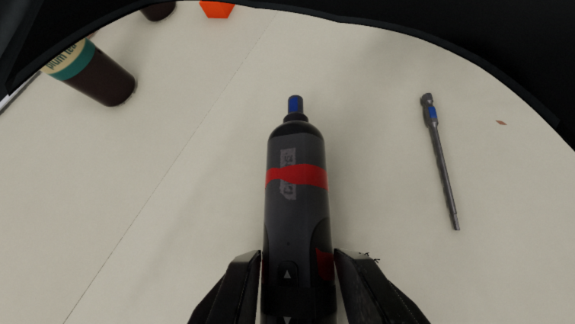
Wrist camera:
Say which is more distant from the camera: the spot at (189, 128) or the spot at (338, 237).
the spot at (189, 128)
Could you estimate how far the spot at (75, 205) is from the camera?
21.1 cm
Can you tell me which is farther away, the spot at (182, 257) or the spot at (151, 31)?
the spot at (151, 31)
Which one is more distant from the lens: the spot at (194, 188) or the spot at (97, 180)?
the spot at (97, 180)
